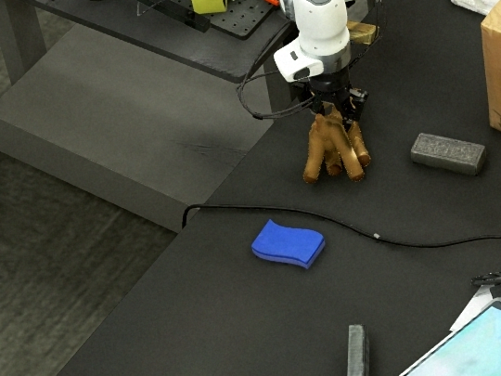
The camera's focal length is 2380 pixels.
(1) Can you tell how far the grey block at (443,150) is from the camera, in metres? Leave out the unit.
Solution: 4.23
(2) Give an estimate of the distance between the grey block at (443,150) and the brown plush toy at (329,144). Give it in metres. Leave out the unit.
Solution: 0.20
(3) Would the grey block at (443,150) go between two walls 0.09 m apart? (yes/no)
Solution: Yes.
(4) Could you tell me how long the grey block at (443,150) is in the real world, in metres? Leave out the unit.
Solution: 0.13
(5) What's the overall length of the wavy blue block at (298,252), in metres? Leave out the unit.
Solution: 0.12
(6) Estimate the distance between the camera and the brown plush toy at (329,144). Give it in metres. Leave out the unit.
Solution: 4.23
